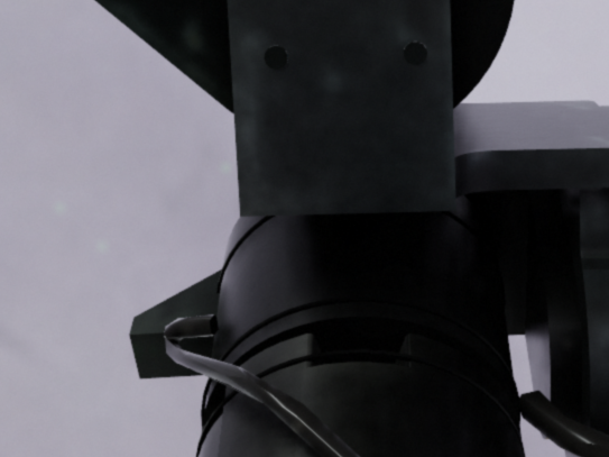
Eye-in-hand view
How far from the camera would you say the surface at (80, 43) is? Reply in plain English. -> It's roughly 54.4 centimeters from the lens.
Work out whether the surface at (273, 12) or the surface at (283, 224) is the more distant one. Reply in plain English. -> That's the surface at (283, 224).
Depth of the surface at (157, 419) from the viewer? Reply in plain English. -> The depth is 59.7 centimeters.
what depth is the surface at (258, 91) at
Reply in plain English. -> Around 22.0 centimeters.
Let me know the depth of the surface at (459, 408). Reply in plain English. -> Roughly 22.3 centimeters from the viewpoint.
Estimate the camera's range to the surface at (440, 283). Reply in plain English. -> The depth is 24.6 centimeters.
What's the spatial distance between the surface at (273, 12) and the surface at (459, 408)? Reply in plain English. -> Estimated: 7.0 centimeters.
